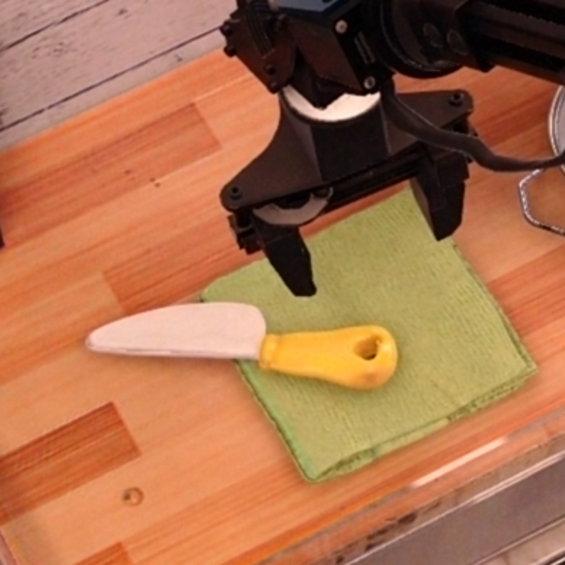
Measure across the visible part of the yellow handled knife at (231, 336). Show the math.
Physical size: about 12.2 cm
Edge pixels: (117, 320), (396, 359)
Apparent size = sqrt((396 - 117)^2 + (359 - 320)^2) = 282 px
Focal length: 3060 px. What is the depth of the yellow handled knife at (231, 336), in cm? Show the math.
Distance from the camera = focal length * physical size / apparent size = 3060 * 12.2 / 282 = 132.4 cm
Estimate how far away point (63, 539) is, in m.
1.228
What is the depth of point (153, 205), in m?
1.309
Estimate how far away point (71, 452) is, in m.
1.249
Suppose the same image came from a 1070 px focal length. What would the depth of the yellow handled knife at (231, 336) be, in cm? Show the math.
Distance from the camera = focal length * physical size / apparent size = 1070 * 12.2 / 282 = 46.3 cm
